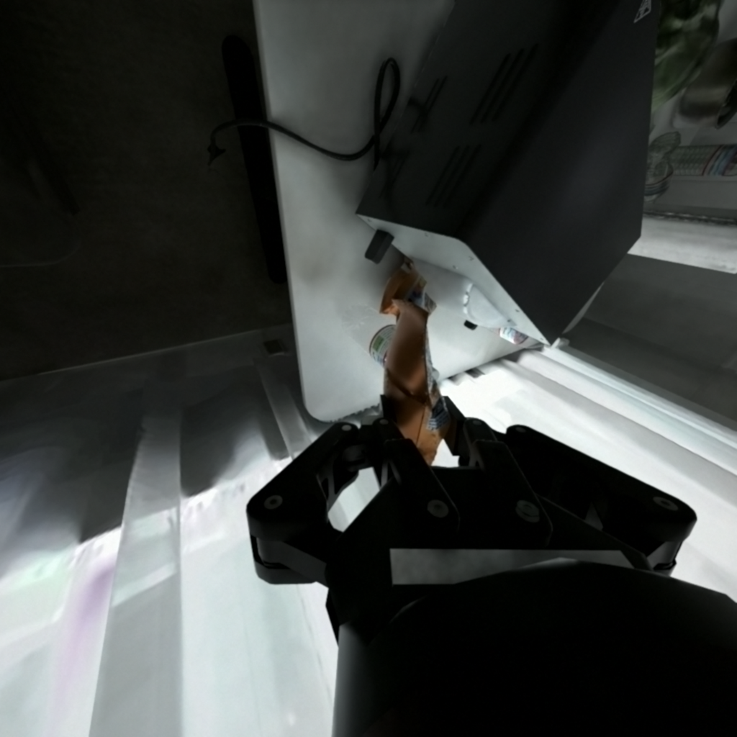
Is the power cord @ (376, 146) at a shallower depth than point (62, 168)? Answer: yes
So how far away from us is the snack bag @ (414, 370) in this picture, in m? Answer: About 0.113 m.
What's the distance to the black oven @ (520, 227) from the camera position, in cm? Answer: Its depth is about 22.6 cm.
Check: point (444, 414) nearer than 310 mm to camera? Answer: yes
